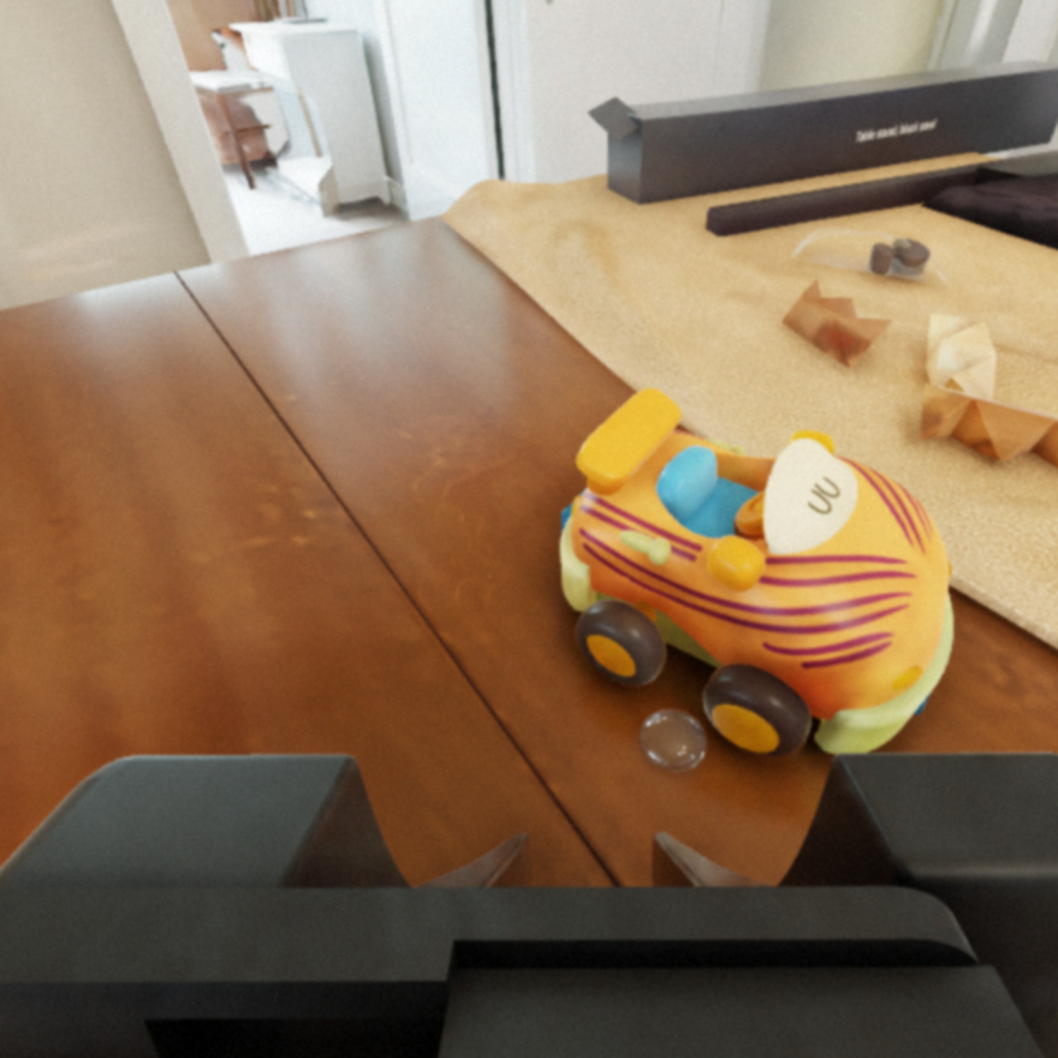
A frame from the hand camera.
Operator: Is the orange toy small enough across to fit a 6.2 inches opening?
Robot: Yes
